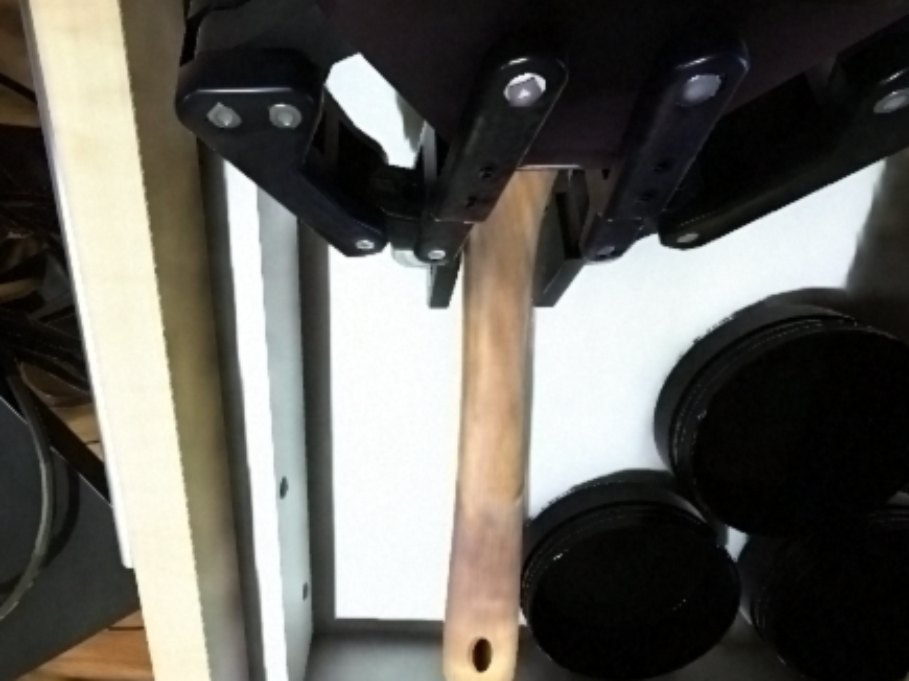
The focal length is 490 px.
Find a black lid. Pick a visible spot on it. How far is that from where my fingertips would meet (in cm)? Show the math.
Where the fingertips would meet: at (488, 282), depth ≈ 17.2 cm
Black lid: at (859, 395), depth ≈ 21.0 cm
Ahead = object depth − fingertip depth = 21.0 − 17.2 = 3.8 cm
Right of the fingertips ≈ 16.6 cm
Down from the fingertips ≈ 4.5 cm
Straight-line distance = √(ahead² + right² + down²) = √(3.8² + 16.6² + 4.5²) = 17.6 cm
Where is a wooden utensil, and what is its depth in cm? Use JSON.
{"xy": [502, 249], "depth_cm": 14.2}
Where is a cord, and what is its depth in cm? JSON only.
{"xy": [40, 546], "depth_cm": 21.2}
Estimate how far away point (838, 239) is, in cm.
19.2
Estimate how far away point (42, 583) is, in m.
0.24
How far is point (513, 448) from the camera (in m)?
0.17
